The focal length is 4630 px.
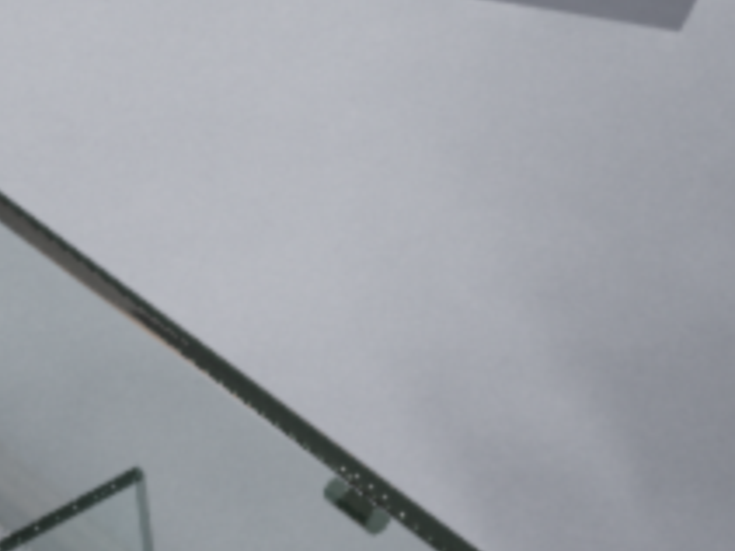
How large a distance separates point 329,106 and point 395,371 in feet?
0.143

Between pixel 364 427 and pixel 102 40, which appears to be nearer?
pixel 364 427

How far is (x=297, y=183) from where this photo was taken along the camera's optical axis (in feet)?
1.493

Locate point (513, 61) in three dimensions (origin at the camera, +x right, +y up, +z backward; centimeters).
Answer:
(1.5, 2.2, -47.0)

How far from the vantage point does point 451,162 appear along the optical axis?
0.457m

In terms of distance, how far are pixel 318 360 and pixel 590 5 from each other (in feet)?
0.251

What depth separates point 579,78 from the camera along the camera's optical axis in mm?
467

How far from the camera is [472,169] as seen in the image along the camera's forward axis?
456 mm

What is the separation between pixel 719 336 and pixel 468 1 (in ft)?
0.202

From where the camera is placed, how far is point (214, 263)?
0.445 meters

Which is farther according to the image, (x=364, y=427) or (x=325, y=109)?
(x=325, y=109)

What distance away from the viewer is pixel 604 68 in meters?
0.468

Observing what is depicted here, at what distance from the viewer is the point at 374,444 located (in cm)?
42.2

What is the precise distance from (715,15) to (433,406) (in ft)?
0.225

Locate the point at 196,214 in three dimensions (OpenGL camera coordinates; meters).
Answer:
(-0.017, 0.006, -0.452)

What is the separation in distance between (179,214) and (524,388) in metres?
0.044

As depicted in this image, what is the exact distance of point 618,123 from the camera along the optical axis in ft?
1.511

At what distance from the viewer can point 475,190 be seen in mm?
453

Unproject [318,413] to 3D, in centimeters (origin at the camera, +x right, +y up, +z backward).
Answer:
(-0.4, -1.3, -42.6)
